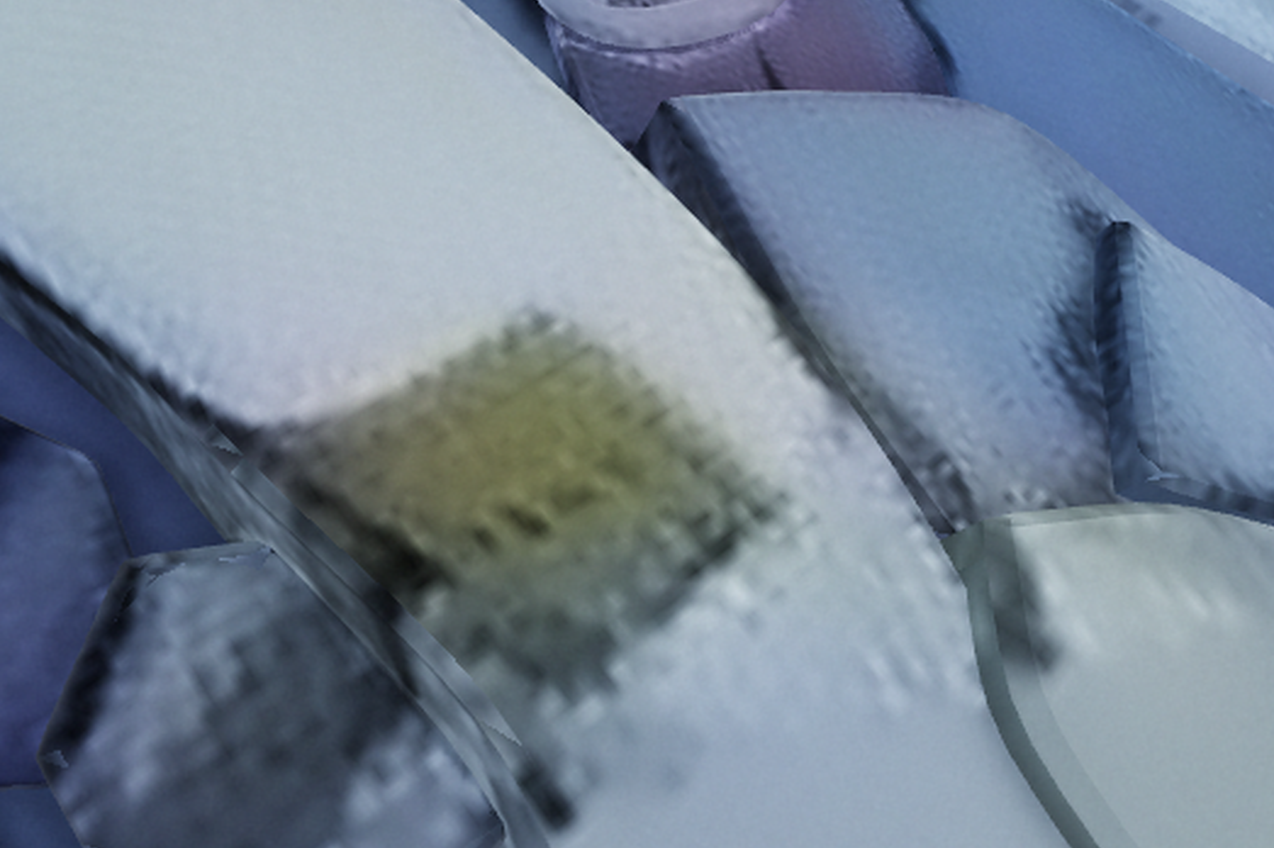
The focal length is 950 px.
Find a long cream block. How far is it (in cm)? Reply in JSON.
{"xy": [739, 712], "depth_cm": 8.6}
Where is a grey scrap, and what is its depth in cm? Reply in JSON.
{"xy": [227, 788], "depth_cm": 8.1}
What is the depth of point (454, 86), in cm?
10.8
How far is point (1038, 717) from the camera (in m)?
0.090
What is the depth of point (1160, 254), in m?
0.144
